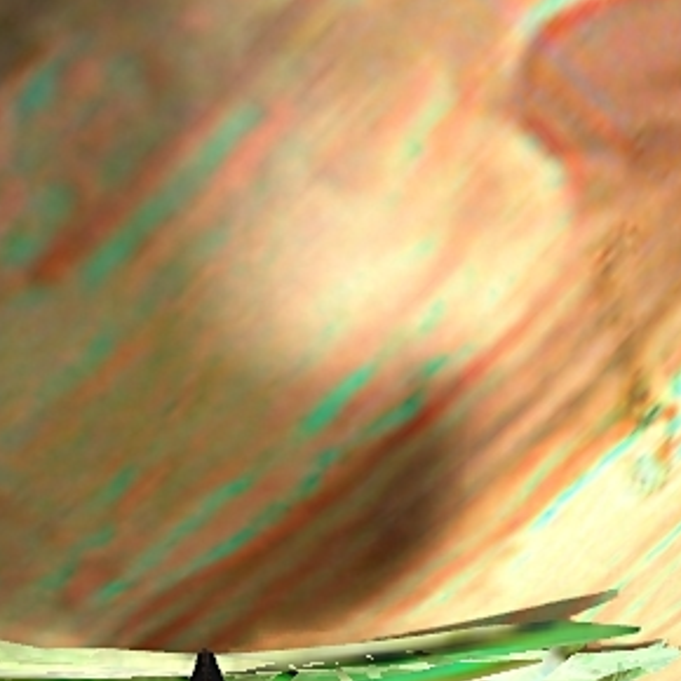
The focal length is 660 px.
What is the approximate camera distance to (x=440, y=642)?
98mm

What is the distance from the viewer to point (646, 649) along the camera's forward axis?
116mm

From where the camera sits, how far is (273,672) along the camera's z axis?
9.4cm

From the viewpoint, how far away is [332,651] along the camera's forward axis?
95 mm

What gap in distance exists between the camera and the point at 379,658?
0.096 metres

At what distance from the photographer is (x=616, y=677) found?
0.116m

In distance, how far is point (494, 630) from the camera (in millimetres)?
99

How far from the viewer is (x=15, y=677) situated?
85 millimetres
